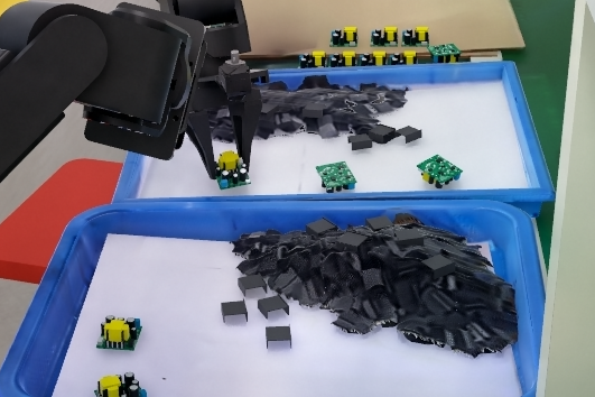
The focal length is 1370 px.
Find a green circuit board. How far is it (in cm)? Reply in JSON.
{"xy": [336, 177], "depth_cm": 138.7}
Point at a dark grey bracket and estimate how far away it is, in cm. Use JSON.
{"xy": [377, 130], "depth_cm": 150.5}
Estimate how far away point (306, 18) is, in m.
1.861
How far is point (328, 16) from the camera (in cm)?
186.6
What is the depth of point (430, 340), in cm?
115.0
